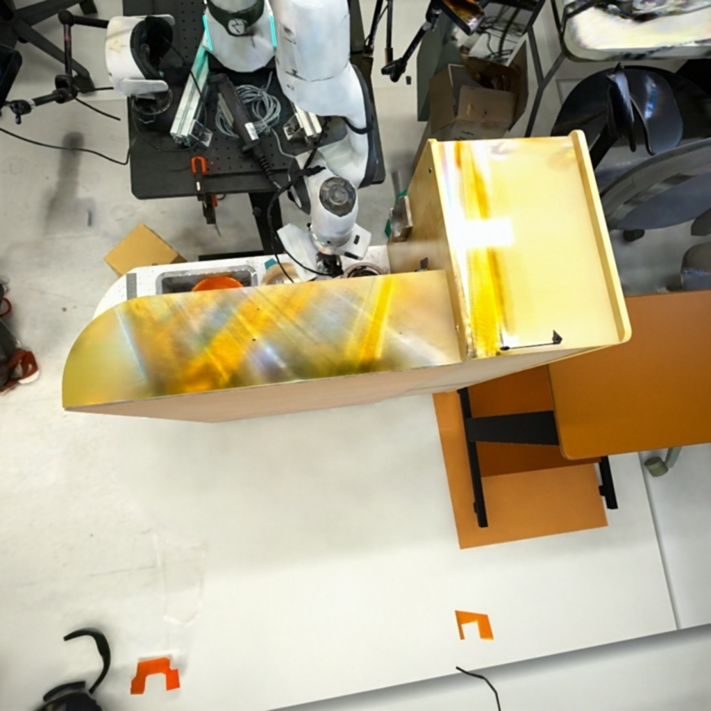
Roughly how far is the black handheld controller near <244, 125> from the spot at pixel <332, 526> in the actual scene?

4.3 ft

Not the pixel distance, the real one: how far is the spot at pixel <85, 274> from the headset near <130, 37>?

3.3 ft

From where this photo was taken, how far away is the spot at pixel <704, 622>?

5.6 ft

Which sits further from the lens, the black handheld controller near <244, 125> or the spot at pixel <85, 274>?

the spot at pixel <85, 274>

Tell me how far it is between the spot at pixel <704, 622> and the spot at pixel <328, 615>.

4.6 ft

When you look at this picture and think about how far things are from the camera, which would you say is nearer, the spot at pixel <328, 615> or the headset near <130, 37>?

the headset near <130, 37>

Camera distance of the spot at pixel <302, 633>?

5.1 ft

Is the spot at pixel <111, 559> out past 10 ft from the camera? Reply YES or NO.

NO

